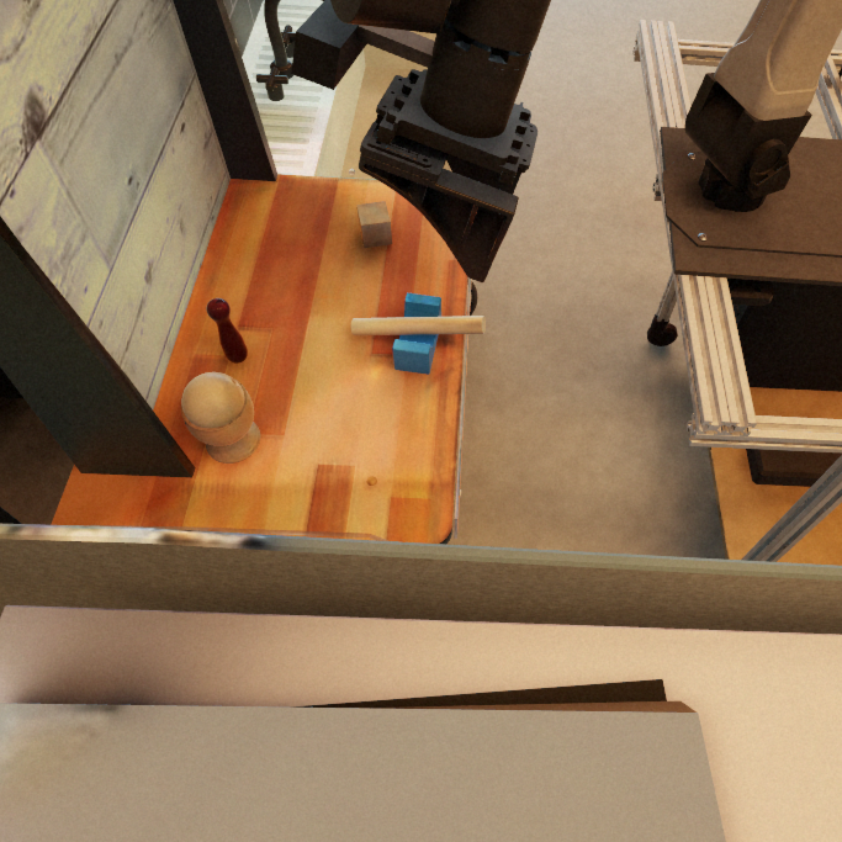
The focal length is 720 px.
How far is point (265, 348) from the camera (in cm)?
62.2
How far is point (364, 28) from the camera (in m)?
0.423
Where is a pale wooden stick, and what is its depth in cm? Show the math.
Pixel: (412, 324)
Edge pixels: (351, 327), (485, 324)
Apparent size = sqrt((485 - 351)**2 + (327 - 324)**2) = 134 px
Actual size ~ 11.7 cm
Depth = focal length * actual size / apparent size = 720 * 11.7 / 134 = 62.9 cm
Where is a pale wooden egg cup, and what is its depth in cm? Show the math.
Pixel: (223, 446)
Edge pixels: (198, 439), (253, 413)
Apparent size = sqrt((253 - 198)**2 + (439 - 413)**2) = 61 px
Actual size ~ 4.3 cm
Depth = focal length * actual size / apparent size = 720 * 4.3 / 61 = 50.8 cm
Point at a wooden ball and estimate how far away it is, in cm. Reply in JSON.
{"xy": [217, 390], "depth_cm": 50.5}
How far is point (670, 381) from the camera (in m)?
1.288
